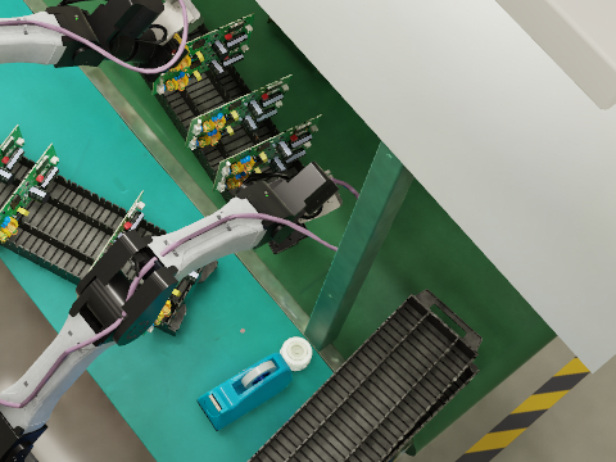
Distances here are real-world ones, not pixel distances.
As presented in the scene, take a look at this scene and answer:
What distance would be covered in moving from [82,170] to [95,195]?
0.077m

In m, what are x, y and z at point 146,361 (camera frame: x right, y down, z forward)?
(-0.249, 0.202, 1.795)

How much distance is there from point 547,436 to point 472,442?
0.574ft

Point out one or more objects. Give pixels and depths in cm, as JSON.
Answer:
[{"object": "blue tape dispenser", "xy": [250, 397], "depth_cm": 174.3}, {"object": "empty board rack", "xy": [380, 377], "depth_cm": 175.0}]

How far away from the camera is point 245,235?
1544 millimetres

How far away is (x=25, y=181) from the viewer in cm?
180.7

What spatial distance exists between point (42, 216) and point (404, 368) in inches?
24.72

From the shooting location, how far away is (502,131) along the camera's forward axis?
1.079 metres

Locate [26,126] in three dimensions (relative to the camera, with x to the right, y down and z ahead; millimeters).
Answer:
(-469, -174, 1938)

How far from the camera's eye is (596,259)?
107.3cm

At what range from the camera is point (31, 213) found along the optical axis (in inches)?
73.35

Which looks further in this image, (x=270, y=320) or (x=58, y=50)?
(x=270, y=320)

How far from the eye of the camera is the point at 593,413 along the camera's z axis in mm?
2617

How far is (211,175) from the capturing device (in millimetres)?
1944

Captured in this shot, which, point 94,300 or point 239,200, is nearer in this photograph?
point 94,300

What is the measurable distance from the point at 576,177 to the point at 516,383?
5.451ft

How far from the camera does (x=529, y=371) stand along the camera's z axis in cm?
263.9
